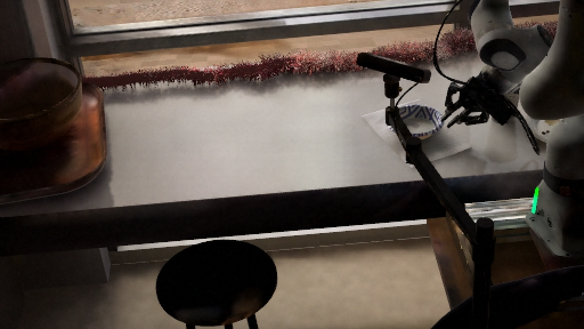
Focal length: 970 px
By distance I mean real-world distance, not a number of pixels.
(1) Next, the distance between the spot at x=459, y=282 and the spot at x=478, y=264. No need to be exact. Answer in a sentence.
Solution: Taking depth into account, the spot at x=459, y=282 and the spot at x=478, y=264 are 0.4 meters apart.
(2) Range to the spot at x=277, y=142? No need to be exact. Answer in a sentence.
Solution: The spot at x=277, y=142 sits 2.5 meters from the camera.
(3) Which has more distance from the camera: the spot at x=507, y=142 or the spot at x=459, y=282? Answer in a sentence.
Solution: Comparing the spot at x=507, y=142 and the spot at x=459, y=282, the more distant object is the spot at x=507, y=142.
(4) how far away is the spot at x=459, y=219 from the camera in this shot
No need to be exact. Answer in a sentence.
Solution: From the viewpoint of this photo, the spot at x=459, y=219 is 1.8 meters away.
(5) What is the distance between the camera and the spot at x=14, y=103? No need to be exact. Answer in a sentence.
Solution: The spot at x=14, y=103 has a depth from the camera of 2.7 meters.
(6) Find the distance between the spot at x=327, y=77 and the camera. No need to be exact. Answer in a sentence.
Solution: The distance from the camera to the spot at x=327, y=77 comes out to 2.8 meters.
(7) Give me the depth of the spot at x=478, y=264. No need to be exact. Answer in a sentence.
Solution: By my estimate, the spot at x=478, y=264 is 1.8 meters from the camera.
